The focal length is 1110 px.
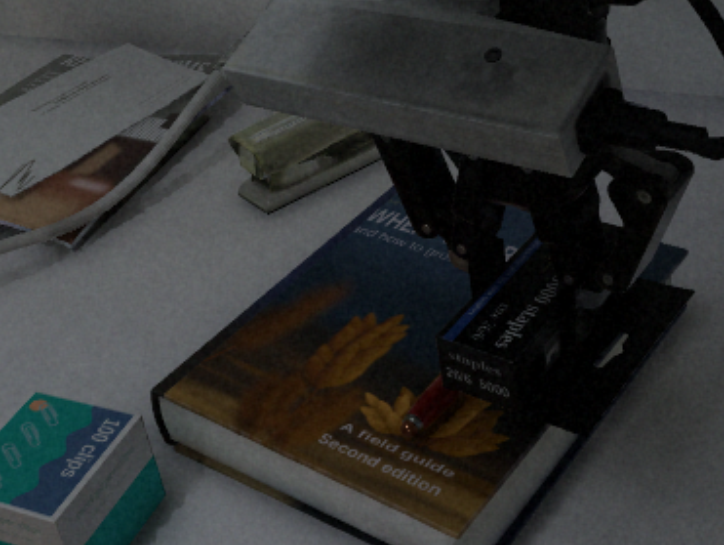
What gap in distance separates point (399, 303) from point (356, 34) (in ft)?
0.83

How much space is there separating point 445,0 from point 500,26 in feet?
0.13

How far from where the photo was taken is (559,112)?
1.071 feet

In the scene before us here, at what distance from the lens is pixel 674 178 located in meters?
0.43

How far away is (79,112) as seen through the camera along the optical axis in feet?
2.98

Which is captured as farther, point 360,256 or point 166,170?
point 166,170

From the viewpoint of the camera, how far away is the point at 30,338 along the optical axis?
69.9 centimetres

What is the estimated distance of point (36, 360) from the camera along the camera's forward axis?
0.68 meters

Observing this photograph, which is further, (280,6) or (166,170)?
(166,170)

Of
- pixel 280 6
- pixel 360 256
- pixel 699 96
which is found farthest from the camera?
pixel 699 96

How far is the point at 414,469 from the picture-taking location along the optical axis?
1.665 ft

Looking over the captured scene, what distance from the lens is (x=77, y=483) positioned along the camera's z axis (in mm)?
504

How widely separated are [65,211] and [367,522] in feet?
1.26

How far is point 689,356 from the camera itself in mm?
614

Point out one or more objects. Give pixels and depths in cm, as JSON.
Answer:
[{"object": "red pen", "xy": [428, 413], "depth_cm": 52.1}, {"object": "cable", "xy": [61, 227], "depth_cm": 76.4}, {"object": "envelope", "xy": [118, 77], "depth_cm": 95.7}, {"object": "black box", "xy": [512, 327], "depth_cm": 48.8}]

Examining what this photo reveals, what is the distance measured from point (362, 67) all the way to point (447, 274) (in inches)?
10.74

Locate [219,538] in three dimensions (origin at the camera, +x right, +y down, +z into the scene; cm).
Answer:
(-7.0, 13.1, 54.2)

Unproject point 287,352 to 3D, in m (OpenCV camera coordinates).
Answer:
(-0.040, 0.043, 0.587)
